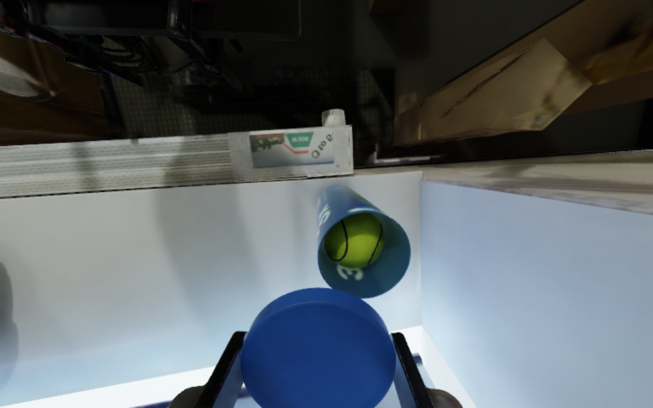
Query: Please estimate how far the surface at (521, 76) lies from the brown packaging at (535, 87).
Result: 3.3cm
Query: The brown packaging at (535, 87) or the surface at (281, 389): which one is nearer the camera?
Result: The surface at (281, 389)
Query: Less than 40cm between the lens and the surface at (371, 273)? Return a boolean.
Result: True
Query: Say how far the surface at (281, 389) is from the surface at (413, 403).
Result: 6.4cm
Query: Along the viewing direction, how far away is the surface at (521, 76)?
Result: 39.6cm
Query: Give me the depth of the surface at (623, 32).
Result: 33.1cm
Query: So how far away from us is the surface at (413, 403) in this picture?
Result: 7.9cm
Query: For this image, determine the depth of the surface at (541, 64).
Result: 36.8cm
